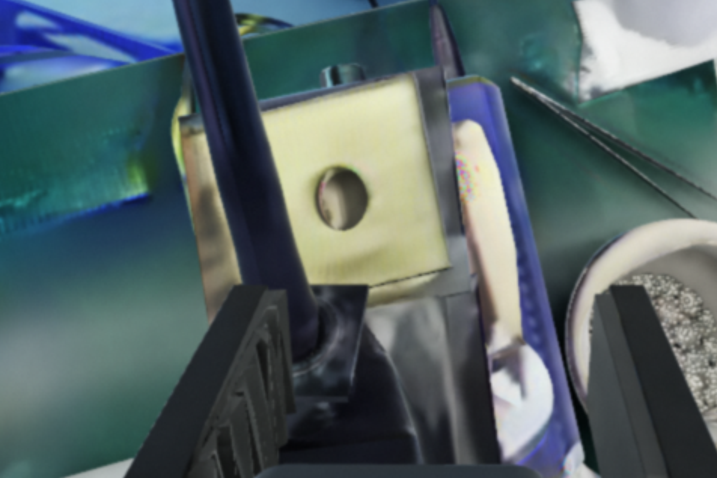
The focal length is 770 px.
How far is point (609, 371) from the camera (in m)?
0.128
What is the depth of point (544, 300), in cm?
29.4
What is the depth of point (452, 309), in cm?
25.7
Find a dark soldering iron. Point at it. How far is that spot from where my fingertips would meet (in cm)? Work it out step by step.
Where the fingertips would meet: at (439, 350), depth ~ 14.9 cm
Dark soldering iron: at (256, 187), depth ~ 17.6 cm
Ahead = object depth - fingertip depth = 17.6 - 14.9 = 2.7 cm
Right of the fingertips ~ -4.3 cm
Down from the fingertips ~ -3.0 cm
Total distance = sqrt(ahead**2 + right**2 + down**2) = sqrt(2.7**2 + (-4.3)**2 + (-3.0)**2) = 5.9 cm
